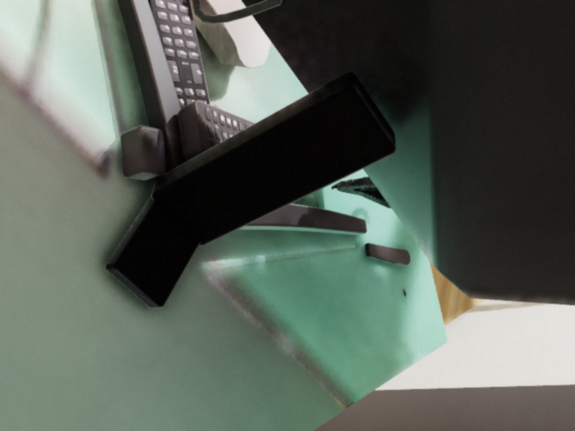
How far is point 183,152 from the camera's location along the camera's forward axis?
49.2 centimetres

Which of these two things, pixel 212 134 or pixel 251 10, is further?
pixel 212 134

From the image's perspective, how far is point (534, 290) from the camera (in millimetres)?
532

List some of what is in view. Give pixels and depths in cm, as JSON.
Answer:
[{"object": "black bar", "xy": [383, 255], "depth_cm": 73.7}]

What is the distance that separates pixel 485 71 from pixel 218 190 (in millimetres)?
194

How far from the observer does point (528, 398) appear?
141.9 centimetres

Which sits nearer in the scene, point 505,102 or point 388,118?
point 505,102

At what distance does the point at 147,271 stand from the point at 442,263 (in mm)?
247

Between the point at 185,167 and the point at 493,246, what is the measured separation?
9.37 inches

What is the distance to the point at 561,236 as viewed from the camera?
46.2 cm

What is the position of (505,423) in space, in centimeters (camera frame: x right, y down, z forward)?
(42.6, 40.6, 131.0)

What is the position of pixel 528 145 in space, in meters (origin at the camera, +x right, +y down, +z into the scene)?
(0.148, -0.043, 0.411)

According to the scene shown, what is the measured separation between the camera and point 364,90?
16.93 inches

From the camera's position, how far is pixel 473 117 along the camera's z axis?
41.4cm

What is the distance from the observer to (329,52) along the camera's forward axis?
430 mm

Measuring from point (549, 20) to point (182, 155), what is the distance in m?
0.27

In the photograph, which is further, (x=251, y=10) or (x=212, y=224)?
(x=212, y=224)

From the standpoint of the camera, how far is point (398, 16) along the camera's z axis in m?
0.38
